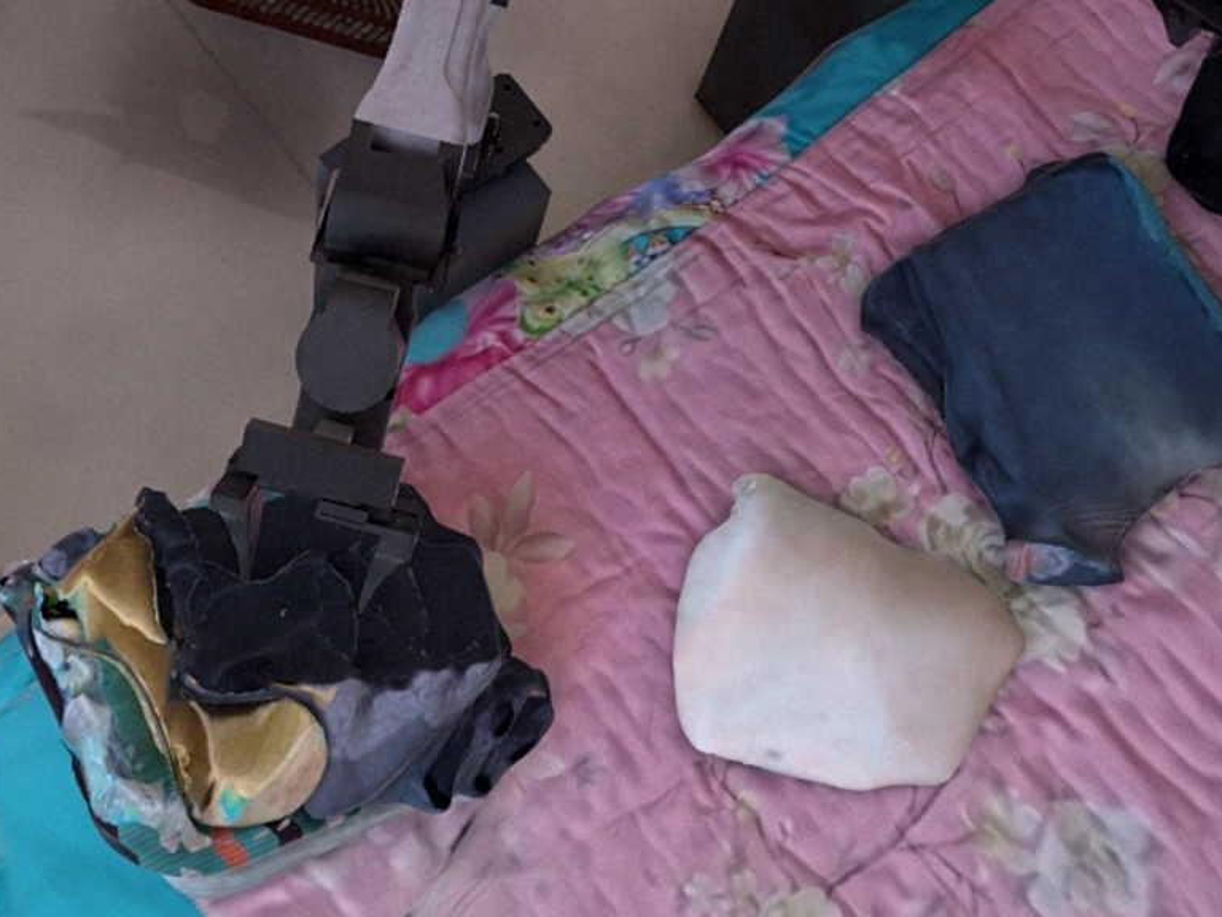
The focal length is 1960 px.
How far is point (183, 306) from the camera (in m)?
2.137
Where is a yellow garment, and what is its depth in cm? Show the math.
Location: (241, 784)
Opposite edges: (82, 554), (291, 813)
Apparent size = √((291 - 82)² + (813 - 554)²) = 333 px
Physical size ≈ 23.3 cm
Distance from the camera = focal length × physical size / apparent size = 1960 × 23.3 / 333 = 137.1 cm
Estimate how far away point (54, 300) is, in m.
2.130
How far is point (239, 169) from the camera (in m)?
2.171
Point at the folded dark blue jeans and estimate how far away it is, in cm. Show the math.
Location: (1106, 352)
Opposite edges: (967, 216), (1156, 504)
Apparent size = √((1156 - 967)² + (504 - 216)²) = 344 px
Physical size ≈ 28.2 cm
Distance from the camera = focal length × physical size / apparent size = 1960 × 28.2 / 344 = 160.7 cm
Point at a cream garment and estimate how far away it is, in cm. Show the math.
Location: (797, 682)
Opposite edges: (682, 589), (981, 722)
Apparent size = √((981 - 682)² + (722 - 589)²) = 327 px
Physical size ≈ 26.4 cm
Distance from the camera = focal length × physical size / apparent size = 1960 × 26.4 / 327 = 158.2 cm
